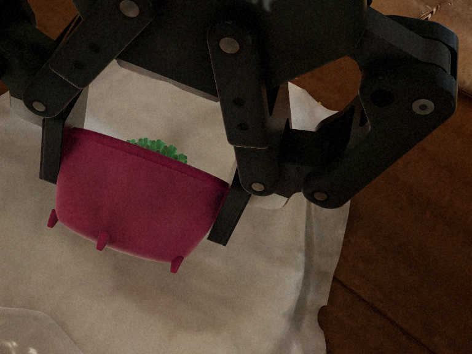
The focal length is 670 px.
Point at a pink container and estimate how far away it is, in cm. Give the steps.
Position in the image: (150, 186)
Endpoints: (57, 177), (210, 228)
Size in pixels = √((210 - 57)² + (228 - 177)²) = 161 px
Real size ≈ 5.2 cm
Depth = focal length · real size / size in pixels = 670 · 5.2 / 161 = 21.6 cm
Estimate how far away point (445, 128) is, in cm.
37.5
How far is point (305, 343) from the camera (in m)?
0.287
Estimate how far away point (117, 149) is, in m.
0.206
